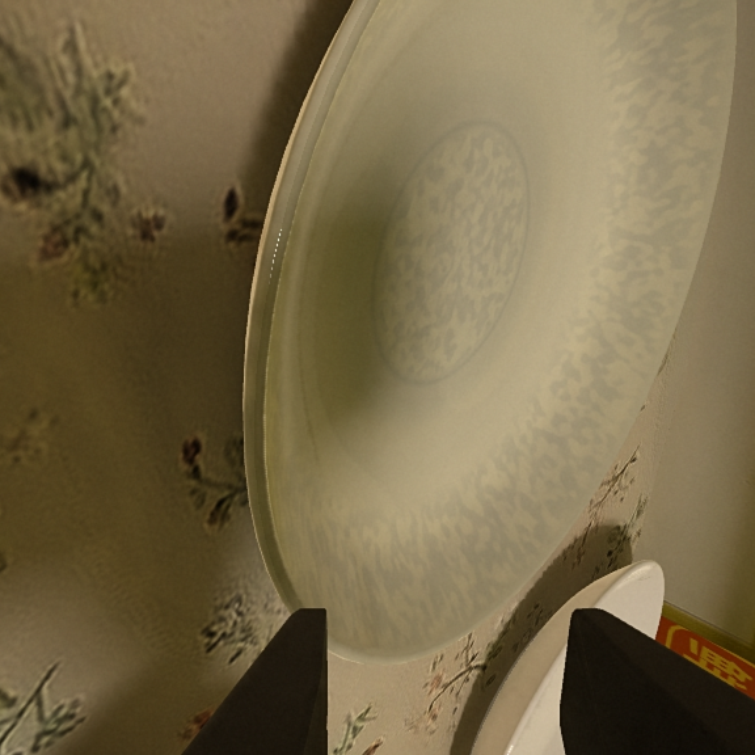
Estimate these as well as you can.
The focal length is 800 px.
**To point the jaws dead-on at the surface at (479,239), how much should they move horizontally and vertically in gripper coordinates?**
Right: 0.021 meters; up: 0.018 meters

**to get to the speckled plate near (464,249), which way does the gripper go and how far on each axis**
Right: 0.017 meters; up: 0.016 meters; forward: 0.115 meters

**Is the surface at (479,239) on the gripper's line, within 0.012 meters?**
No

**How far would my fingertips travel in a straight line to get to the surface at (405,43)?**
0.105 meters

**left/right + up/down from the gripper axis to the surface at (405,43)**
Right: 0.001 meters; up: 0.058 meters

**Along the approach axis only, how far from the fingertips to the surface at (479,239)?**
0.119 meters

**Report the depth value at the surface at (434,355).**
0.186 meters

